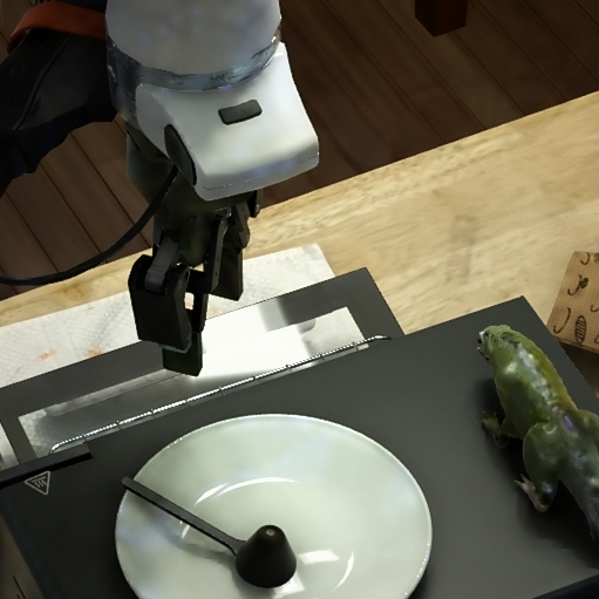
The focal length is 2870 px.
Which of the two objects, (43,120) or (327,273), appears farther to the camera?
(327,273)

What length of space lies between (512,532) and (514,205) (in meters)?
0.531

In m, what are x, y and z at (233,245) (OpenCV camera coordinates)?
(-0.036, -0.030, 1.585)

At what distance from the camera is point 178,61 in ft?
4.595

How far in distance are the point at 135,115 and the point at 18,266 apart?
6.286ft

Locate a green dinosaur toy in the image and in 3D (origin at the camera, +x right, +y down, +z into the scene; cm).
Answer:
(532, 382), at (13.2, 4.7, 162.0)

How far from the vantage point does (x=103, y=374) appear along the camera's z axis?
74.74 inches

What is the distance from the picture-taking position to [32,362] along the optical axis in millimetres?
1979

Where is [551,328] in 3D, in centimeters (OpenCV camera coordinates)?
(17.2, 2.0, 196.5)

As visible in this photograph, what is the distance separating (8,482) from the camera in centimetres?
163.8

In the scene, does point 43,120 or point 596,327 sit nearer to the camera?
point 43,120

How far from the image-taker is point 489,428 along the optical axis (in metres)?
1.663

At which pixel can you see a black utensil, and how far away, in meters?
(273, 556), 1.561 meters

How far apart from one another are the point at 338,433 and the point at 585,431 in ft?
0.471

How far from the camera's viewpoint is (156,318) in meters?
1.502

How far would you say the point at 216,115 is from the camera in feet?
4.621

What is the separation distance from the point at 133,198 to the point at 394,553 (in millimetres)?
1872

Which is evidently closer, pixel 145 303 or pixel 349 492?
pixel 145 303

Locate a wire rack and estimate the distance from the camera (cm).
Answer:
(352, 346), 188.8 cm

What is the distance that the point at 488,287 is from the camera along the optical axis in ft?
6.707
